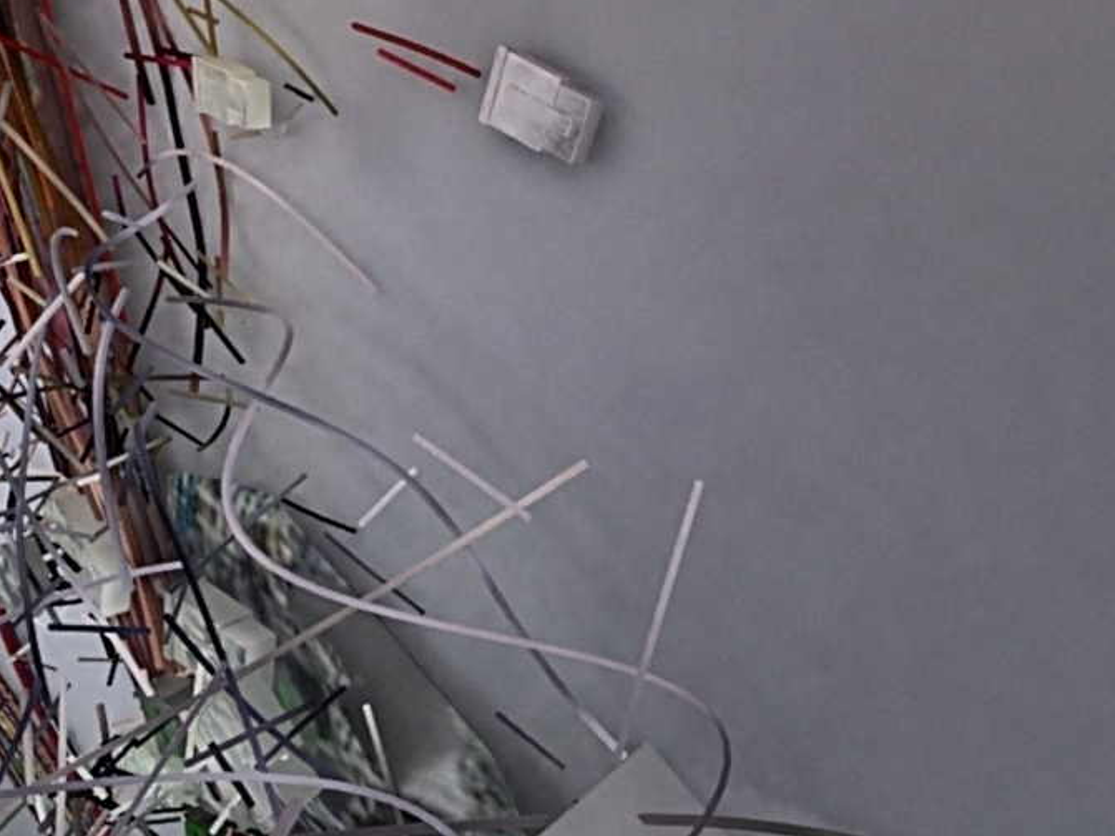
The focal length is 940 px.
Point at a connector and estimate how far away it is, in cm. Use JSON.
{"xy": [567, 120], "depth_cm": 18.9}
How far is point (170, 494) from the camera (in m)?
0.307
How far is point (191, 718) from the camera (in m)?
0.175
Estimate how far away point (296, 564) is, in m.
0.269
